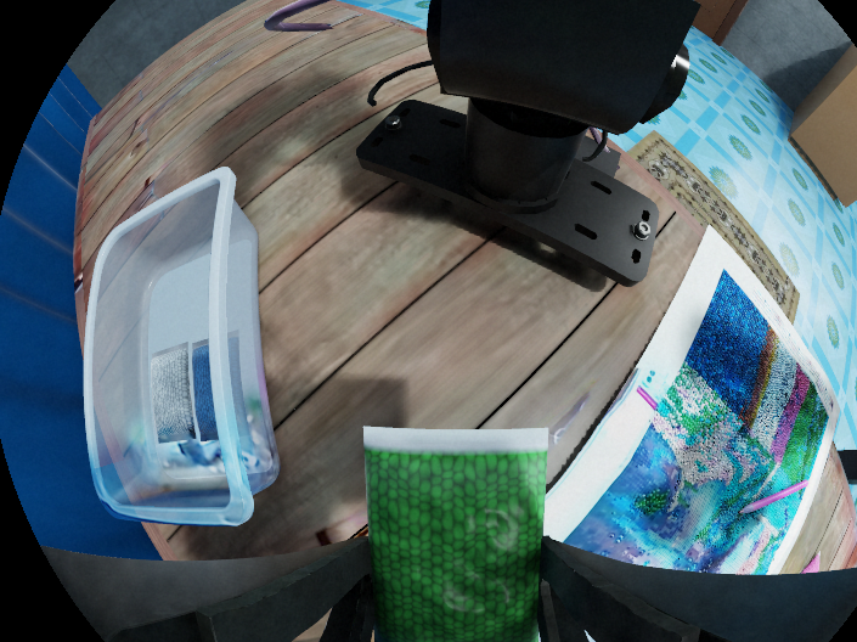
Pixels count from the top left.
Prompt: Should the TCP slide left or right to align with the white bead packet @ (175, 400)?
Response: left

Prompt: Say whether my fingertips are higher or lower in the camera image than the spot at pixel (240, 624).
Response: higher

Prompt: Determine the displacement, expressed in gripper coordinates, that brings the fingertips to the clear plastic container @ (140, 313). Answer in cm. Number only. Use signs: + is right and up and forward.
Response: (-27.1, 7.9, 10.3)

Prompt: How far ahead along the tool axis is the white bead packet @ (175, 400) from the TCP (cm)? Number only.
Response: 8.7

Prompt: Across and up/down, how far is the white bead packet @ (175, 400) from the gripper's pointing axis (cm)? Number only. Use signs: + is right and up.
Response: (-19.8, 1.6)

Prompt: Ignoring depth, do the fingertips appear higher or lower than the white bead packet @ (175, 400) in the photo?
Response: lower

